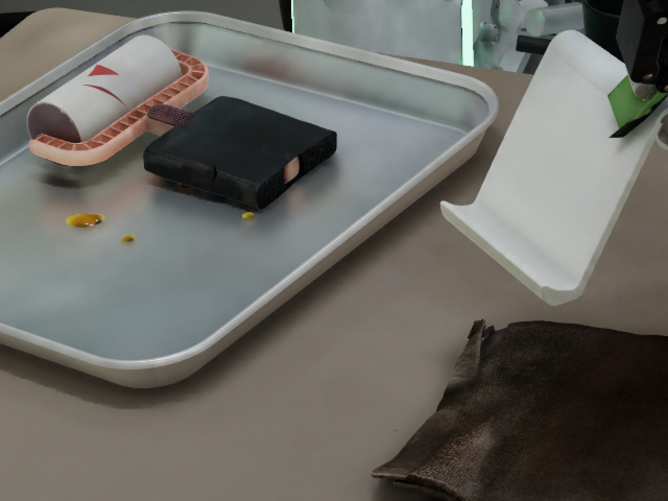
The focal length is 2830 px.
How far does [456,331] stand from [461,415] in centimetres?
10.6

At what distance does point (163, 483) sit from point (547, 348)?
22.1cm

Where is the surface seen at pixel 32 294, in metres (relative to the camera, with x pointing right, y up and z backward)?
(-0.175, -0.026, -1.644)

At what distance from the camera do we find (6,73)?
74.79 inches

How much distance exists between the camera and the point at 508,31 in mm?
2116

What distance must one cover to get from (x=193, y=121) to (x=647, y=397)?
1.336 ft

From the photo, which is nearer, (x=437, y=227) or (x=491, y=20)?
(x=437, y=227)

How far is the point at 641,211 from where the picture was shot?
1.660 metres

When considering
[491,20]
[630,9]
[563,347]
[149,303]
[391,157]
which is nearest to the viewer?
[630,9]

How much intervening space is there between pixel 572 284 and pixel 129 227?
1.210 feet

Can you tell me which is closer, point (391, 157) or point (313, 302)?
point (313, 302)

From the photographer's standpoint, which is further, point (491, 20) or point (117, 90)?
point (491, 20)

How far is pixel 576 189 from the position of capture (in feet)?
4.725

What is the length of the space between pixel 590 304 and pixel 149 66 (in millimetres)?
370

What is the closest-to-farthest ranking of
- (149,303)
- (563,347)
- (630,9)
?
(630,9) < (563,347) < (149,303)

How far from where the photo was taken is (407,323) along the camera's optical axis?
1.580 meters

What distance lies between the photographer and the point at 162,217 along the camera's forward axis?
170.7 centimetres

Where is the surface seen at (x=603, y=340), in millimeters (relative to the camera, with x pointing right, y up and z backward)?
(145, -49, -1525)

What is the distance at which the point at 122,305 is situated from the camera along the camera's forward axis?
1.624m

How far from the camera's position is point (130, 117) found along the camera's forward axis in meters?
1.769

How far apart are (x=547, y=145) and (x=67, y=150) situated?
384 mm

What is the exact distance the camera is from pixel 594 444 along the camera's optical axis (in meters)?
1.444

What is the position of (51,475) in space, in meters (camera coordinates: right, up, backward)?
(-0.148, -0.118, -1.486)
